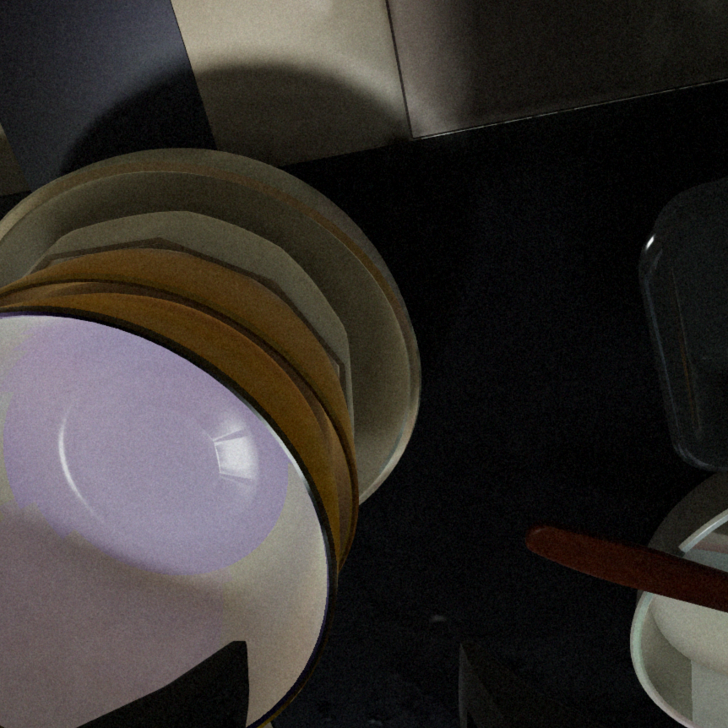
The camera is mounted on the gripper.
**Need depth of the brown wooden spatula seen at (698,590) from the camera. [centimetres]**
34.3 cm

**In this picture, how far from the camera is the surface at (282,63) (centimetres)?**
28.0 cm

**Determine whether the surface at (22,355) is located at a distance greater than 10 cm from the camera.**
yes

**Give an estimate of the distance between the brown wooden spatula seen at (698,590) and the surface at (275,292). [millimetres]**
218 mm

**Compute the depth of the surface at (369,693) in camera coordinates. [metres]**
0.470 m

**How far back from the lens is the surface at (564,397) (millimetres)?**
355 mm

